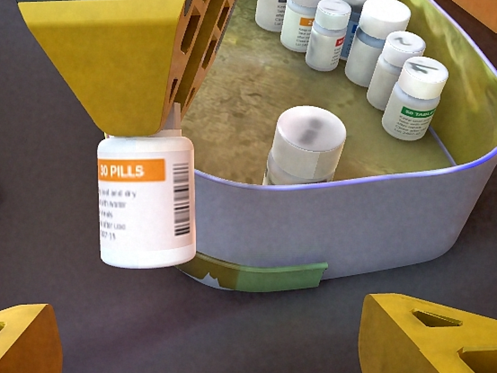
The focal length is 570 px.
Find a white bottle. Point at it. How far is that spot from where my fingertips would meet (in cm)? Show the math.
Where the fingertips would meet: pixel (209, 324), depth ≈ 9.6 cm
White bottle: pixel (155, 229), depth ≈ 14.3 cm
Ahead = object depth - fingertip depth = 14.3 - 9.6 = 4.7 cm
Right of the fingertips ≈ -1.4 cm
Down from the fingertips ≈ -1.0 cm
Distance = √(ahead² + right² + down²) = √(4.7² + (-1.4)² + (-1.0)²) = 5.0 cm
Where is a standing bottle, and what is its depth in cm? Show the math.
Position in the image: (421, 75)
Edges: (396, 138), (432, 59)
Apparent span = √((432 - 396)² + (138 - 59)²) = 87 px
Real span ≈ 5.4 cm
Distance = focal length · real span / apparent span = 570 · 5.4 / 87 = 35.4 cm
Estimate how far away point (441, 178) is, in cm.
25.8
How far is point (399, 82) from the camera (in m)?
0.360
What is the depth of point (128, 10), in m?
0.118
